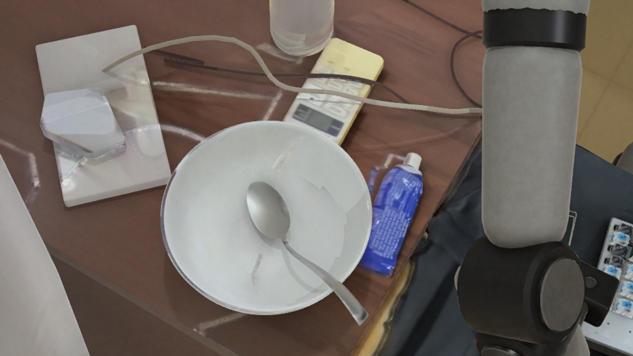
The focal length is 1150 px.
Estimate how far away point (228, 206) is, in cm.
101.5
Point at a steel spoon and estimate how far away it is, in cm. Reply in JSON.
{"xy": [273, 226], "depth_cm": 100.4}
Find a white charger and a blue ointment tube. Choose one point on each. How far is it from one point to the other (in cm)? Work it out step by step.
White charger: pixel (67, 119), depth ≈ 102.9 cm
Blue ointment tube: pixel (403, 179), depth ≈ 103.3 cm
Gap in the image plane ≈ 30.5 cm
Depth gap = 103.3 - 102.9 = 0.4 cm
Distance = √(gap in the image plane² + depth gap²) = √(30.5² + 0.4²) = 30.5 cm
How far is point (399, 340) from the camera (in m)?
0.987
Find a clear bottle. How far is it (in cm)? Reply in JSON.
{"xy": [303, 6], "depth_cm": 103.4}
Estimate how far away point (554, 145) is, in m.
0.695
